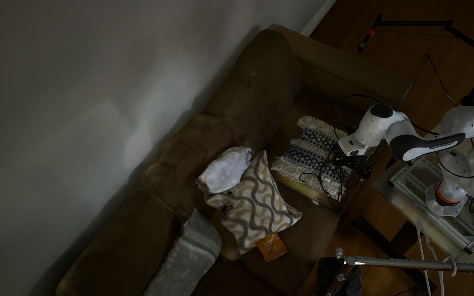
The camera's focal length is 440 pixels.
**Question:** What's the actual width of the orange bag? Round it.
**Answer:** roughly 13 cm

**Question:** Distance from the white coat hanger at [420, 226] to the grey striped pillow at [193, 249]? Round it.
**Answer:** roughly 120 cm

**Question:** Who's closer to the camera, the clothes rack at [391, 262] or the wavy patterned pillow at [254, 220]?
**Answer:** the clothes rack

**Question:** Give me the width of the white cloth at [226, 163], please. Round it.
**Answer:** roughly 18 cm

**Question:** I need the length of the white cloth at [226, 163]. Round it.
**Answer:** roughly 38 cm

